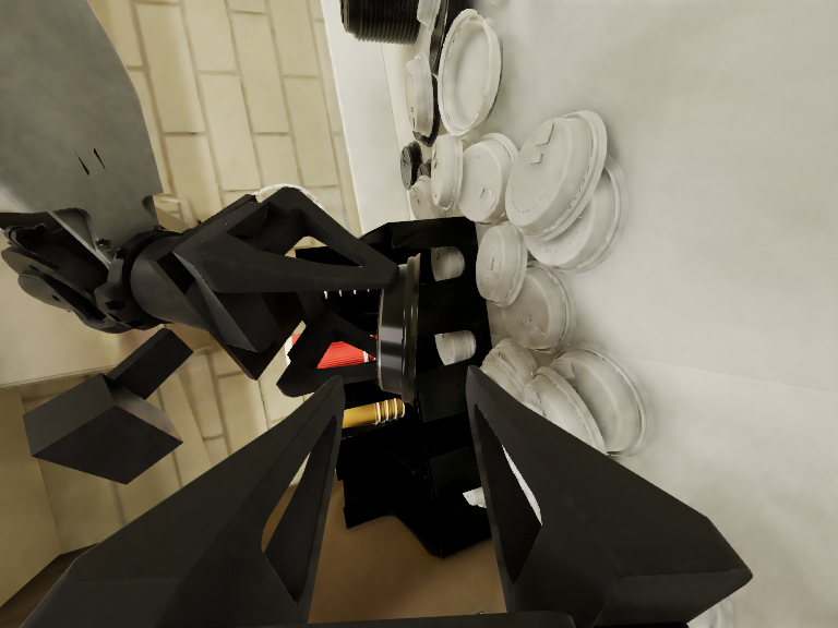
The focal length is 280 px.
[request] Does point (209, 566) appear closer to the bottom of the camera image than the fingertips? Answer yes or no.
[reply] Yes.
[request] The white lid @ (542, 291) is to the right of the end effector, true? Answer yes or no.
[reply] Yes.
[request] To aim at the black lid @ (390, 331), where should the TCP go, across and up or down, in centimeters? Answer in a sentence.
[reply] Before approaching the black lid @ (390, 331), the arm must first move 0.7 cm to the left and 1.2 cm up.
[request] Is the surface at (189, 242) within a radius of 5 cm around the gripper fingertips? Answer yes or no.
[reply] No.
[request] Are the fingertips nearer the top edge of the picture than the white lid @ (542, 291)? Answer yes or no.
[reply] No.
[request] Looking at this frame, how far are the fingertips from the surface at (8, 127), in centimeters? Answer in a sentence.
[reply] Right now, the surface at (8, 127) is 21.8 cm from the gripper tips.
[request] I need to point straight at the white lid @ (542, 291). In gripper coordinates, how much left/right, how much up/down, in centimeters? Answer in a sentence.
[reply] To line the gripper up with the white lid @ (542, 291) in its own frame, it should move 10.8 cm to the right and 1.5 cm down.
